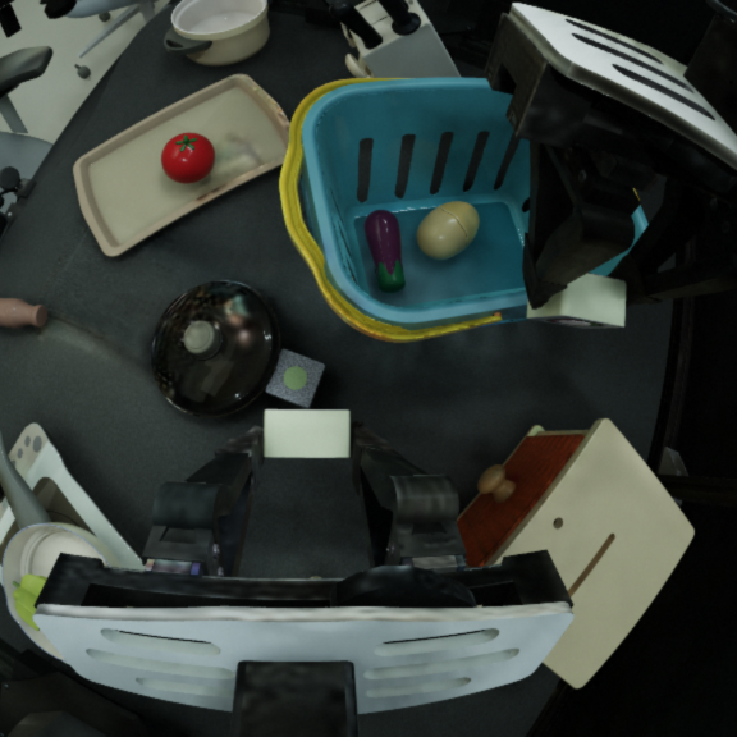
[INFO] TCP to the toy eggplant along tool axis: 18 cm
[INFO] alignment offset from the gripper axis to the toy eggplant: Right by 6 cm, up by 7 cm
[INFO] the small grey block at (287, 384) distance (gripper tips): 14 cm
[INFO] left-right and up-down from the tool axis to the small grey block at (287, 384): Left by 2 cm, down by 4 cm
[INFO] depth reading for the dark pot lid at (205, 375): 33 cm
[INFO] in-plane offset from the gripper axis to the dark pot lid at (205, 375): Left by 8 cm, down by 3 cm
